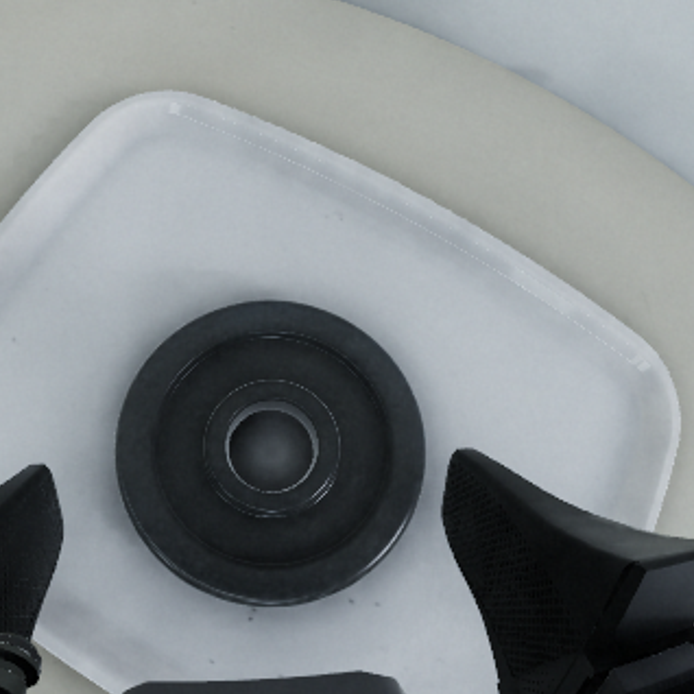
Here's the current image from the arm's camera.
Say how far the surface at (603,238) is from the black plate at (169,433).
approx 20.0 cm
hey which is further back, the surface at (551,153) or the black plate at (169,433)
The surface at (551,153), by depth.
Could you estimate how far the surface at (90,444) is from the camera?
Close to 15.0 cm.
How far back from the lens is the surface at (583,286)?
Approximately 20.9 cm.
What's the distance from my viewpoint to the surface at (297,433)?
Approximately 16.3 cm.
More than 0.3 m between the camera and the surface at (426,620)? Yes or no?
No.
